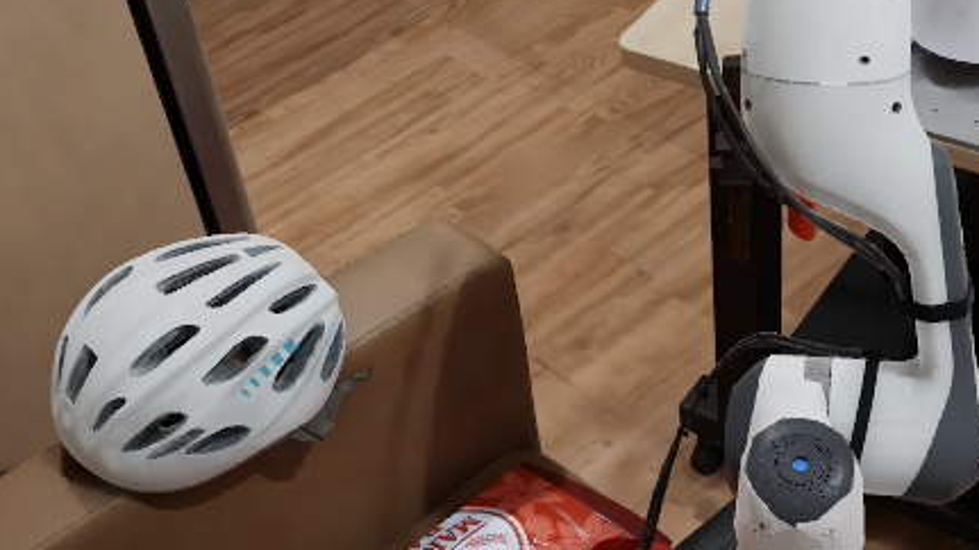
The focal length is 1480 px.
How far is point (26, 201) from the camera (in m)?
1.60
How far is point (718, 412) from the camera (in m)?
1.94
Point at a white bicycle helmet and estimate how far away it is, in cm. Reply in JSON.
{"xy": [155, 298], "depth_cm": 117.3}
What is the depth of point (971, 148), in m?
1.34
